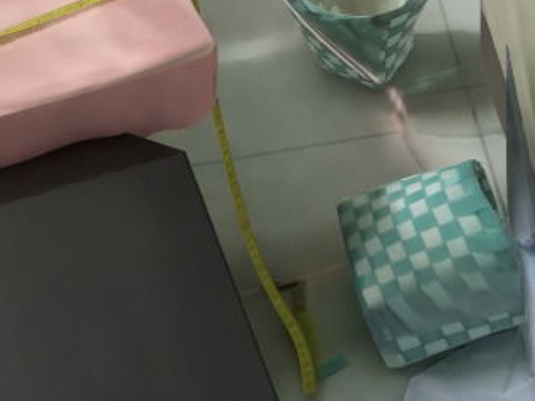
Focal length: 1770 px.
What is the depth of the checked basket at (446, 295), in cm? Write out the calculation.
Physical size: about 15.6 cm
Opposite edges: (406, 178), (461, 343)
Size in pixels = sqrt((461 - 406)^2 + (343 - 178)^2) = 174 px
Depth = focal length * physical size / size in pixels = 1770 * 15.6 / 174 = 158.7 cm
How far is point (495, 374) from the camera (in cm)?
157.8
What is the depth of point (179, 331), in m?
1.36
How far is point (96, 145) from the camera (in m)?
1.52
